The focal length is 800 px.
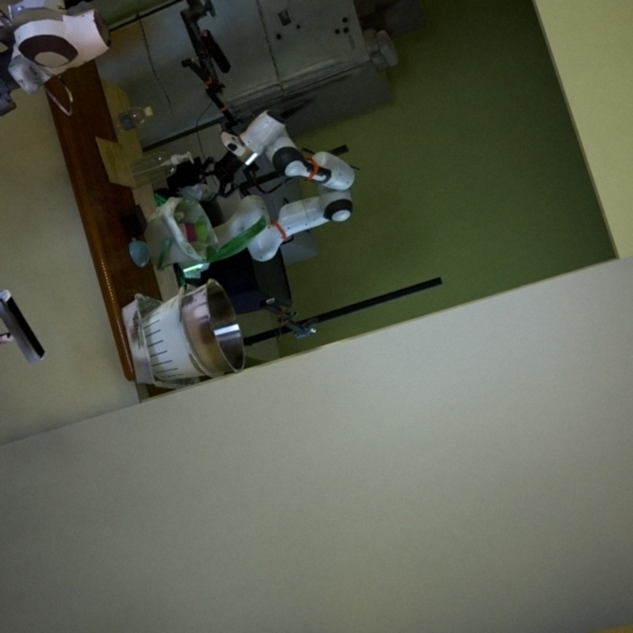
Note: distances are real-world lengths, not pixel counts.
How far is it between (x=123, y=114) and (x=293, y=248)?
214.0cm

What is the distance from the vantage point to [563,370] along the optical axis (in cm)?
178.6

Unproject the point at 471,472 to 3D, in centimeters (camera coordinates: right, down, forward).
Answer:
(35.4, 35.8, 183.2)

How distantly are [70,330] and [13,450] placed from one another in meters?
0.36

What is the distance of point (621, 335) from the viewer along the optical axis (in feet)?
5.76

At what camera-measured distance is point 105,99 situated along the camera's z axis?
2352 mm

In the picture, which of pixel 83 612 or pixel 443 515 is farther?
pixel 83 612

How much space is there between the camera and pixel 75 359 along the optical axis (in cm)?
212.2

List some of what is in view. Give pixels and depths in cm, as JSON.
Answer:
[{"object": "steel bowl", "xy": [208, 330], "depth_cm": 196.9}]

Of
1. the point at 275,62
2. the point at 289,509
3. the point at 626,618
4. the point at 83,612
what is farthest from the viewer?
the point at 275,62

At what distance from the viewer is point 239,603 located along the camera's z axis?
1972 millimetres

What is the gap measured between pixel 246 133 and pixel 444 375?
44.25 inches

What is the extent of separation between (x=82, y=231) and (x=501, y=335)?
1.12 metres

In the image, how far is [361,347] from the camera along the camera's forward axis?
191.3cm

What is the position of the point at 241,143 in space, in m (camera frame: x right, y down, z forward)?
(-0.240, -0.549, 2.538)

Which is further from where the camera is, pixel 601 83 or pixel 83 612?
pixel 83 612

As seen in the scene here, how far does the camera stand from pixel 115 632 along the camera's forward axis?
6.757 ft

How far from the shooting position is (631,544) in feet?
5.69
